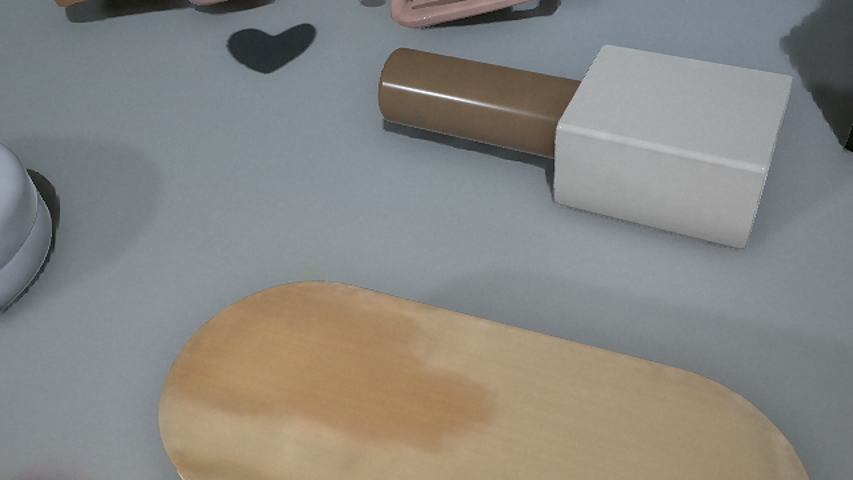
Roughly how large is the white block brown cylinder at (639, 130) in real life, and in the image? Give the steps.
Physical size ≈ 3.8 cm
Edge pixels: (563, 112), (770, 163)
Apparent size = √((770 - 563)² + (163 - 112)²) = 213 px
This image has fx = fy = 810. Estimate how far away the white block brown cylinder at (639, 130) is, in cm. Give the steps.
Distance = focal length × physical size / apparent size = 810 × 3.8 / 213 = 14.5 cm
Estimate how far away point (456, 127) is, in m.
0.173
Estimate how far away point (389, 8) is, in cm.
22.8
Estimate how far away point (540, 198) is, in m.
0.168
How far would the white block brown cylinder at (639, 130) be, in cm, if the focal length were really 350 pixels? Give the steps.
Distance = focal length × physical size / apparent size = 350 × 3.8 / 213 = 6.2 cm
